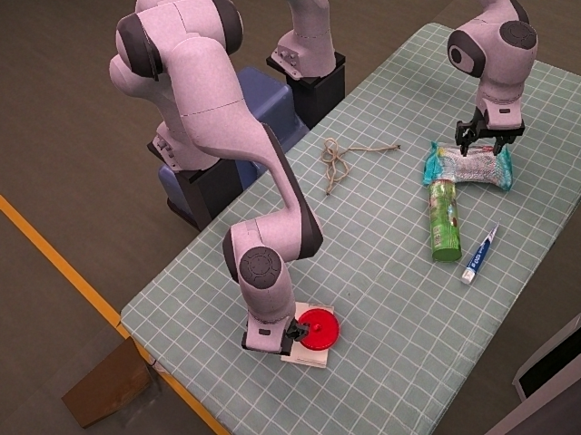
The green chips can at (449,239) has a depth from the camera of 1130 millimetres.
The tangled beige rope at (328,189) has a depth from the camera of 1309 millimetres.
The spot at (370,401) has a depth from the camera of 1010 millimetres.
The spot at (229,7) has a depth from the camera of 833 millimetres.
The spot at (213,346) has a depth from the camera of 1110 millimetres.
